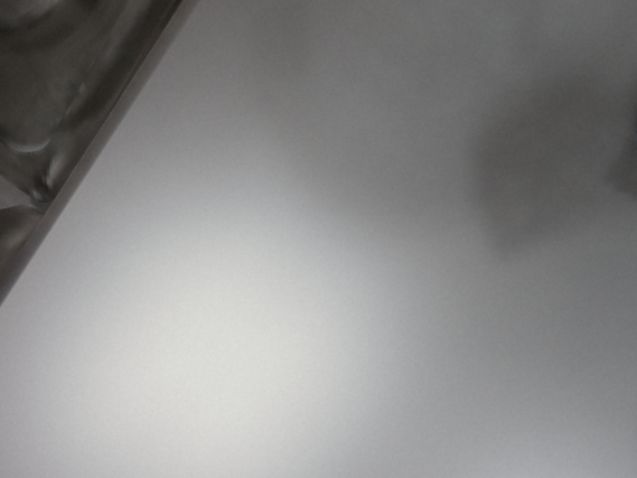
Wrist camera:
- Where along the depth axis is point (44, 96), counting from the camera? [mm] Format: JSON
- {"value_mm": 345}
- Depth of point (68, 9) from the viewer? [mm] Format: JSON
- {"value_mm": 334}
- How long would a straight line from point (64, 101) to point (44, 96) be? [mm] Format: JSON
- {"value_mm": 9}
- From the camera, how far is point (63, 101)? [mm] Format: JSON
- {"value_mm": 343}
- Can you tell how far point (123, 45) is from the camera? [mm] Format: JSON
- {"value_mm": 327}
